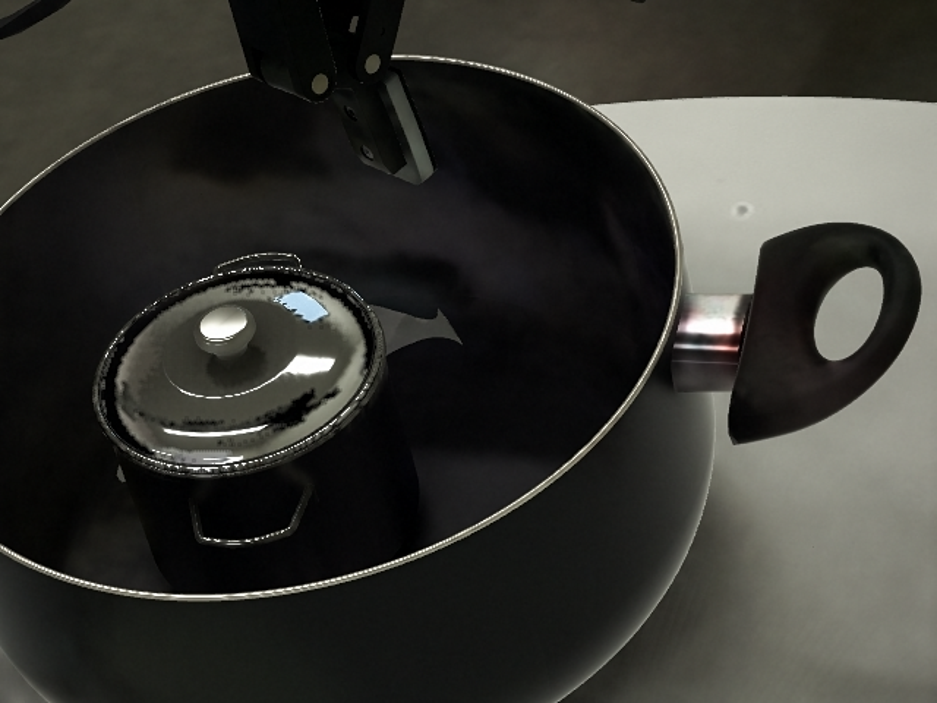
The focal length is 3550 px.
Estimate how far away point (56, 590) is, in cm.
102.1
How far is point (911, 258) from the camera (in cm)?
103.6
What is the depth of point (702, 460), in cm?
108.1
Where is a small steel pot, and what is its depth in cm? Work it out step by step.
Location: (309, 506)
Edge pixels: (143, 529), (404, 426)
Span in pixels = sqrt((404 - 143)^2 + (529 - 426)^2) = 281 px
Physical span: about 8.9 cm
Distance from the camera = focal length * physical span / span in pixels = 3550 * 8.9 / 281 = 112.4 cm
